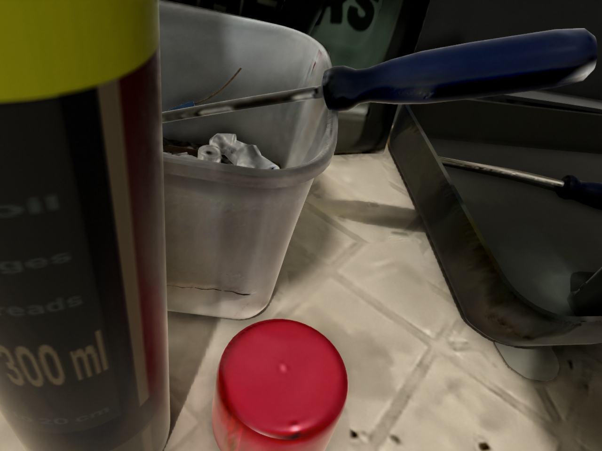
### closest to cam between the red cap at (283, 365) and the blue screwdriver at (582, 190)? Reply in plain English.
Closer: the red cap

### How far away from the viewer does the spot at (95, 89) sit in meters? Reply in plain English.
Estimated at 0.065 m.

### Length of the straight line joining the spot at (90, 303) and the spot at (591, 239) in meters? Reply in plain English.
Close to 0.379 m.

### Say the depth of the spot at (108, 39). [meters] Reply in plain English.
Estimated at 0.063 m.

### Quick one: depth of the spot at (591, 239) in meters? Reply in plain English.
It's 0.351 m away.

